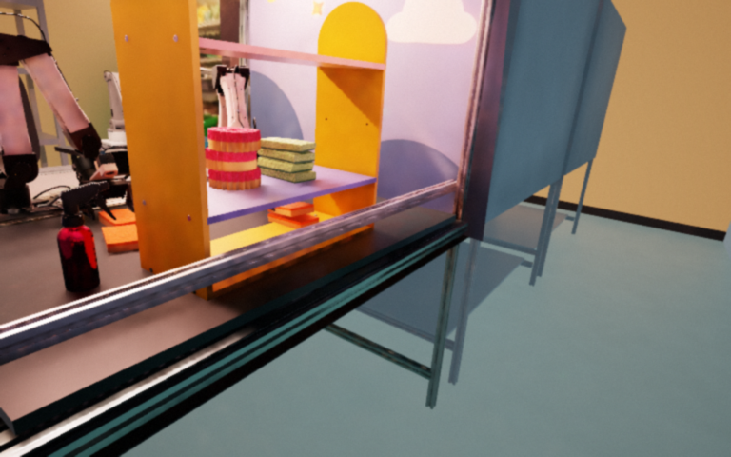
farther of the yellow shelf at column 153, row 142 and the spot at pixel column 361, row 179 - The spot at pixel column 361, row 179.
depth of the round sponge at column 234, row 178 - 818 millimeters.
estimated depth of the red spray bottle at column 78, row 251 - 674 millimeters.
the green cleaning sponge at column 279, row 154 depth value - 929 millimeters.
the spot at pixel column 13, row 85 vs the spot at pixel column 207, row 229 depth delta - 271 millimeters.
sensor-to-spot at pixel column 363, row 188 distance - 1075 millimeters.
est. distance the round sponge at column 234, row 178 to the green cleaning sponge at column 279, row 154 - 144 millimeters.
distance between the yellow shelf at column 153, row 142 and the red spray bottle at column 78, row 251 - 213 millimeters.
